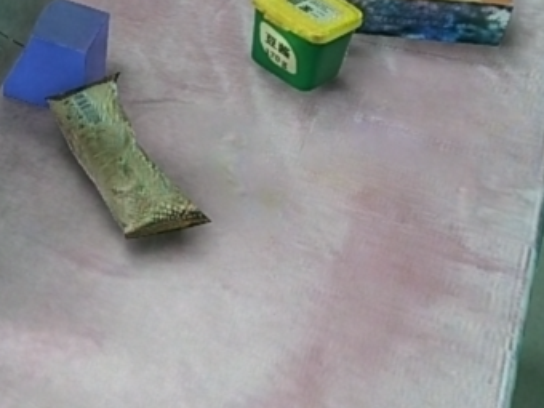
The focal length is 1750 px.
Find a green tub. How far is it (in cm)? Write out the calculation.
Pixel: (296, 52)
Edge pixels: (252, 43), (342, 63)
Span in the image = sqrt((342 - 252)^2 + (63 - 43)^2) = 92 px
Actual span: about 8.4 cm
Distance = focal length * actual span / span in the image = 1750 * 8.4 / 92 = 159.8 cm
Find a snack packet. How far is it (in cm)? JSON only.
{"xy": [132, 204], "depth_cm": 140.5}
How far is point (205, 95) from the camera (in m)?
1.580
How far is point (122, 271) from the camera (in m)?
1.380
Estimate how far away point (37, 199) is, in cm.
143.5
